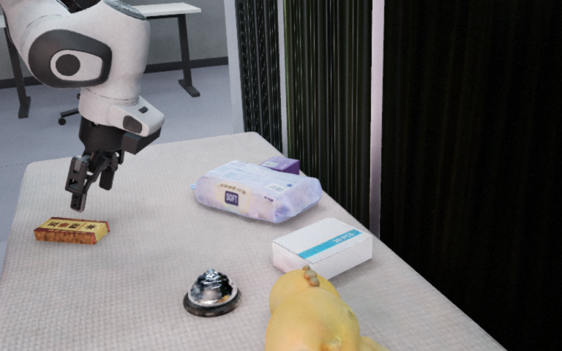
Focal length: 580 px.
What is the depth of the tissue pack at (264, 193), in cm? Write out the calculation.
Physical size ≈ 22.8 cm
Edges: (198, 178), (314, 205)
Size in pixels = √((314 − 198)² + (205 − 178)²) = 119 px
Distance = focal length × physical size / size in pixels = 580 × 22.8 / 119 = 111.1 cm
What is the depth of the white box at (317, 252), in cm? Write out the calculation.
Physical size ≈ 14.5 cm
Edges: (279, 268), (365, 233)
Size in pixels = √((365 − 279)² + (268 − 233)²) = 93 px
Distance = focal length × physical size / size in pixels = 580 × 14.5 / 93 = 90.4 cm
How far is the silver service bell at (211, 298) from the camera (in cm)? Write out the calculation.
Physical size ≈ 6.8 cm
Edges: (198, 316), (229, 277)
Size in pixels = √((229 − 198)² + (316 − 277)²) = 50 px
Distance = focal length × physical size / size in pixels = 580 × 6.8 / 50 = 78.9 cm
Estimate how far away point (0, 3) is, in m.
0.834
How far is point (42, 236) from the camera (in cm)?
100.6
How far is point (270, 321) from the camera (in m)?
0.643
